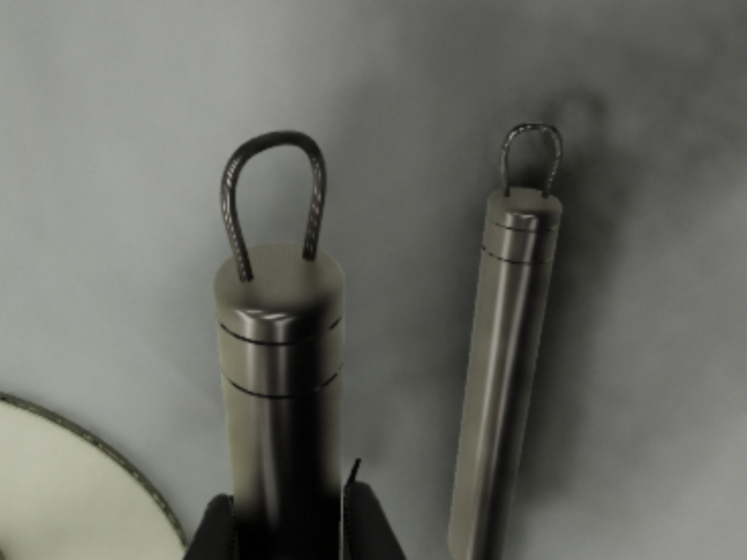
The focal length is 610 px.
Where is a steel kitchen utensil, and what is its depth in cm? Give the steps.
Pixel: (293, 558)
Endpoints: (229, 465), (340, 461)
Apparent size = √((340 − 229)² + (465 − 461)²) = 111 px
Actual size ≈ 1.4 cm
Distance = focal length × actual size / apparent size = 610 × 1.4 / 111 = 7.7 cm
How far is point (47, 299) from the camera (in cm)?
16.2
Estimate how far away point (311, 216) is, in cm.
6.8
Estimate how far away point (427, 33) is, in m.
0.127
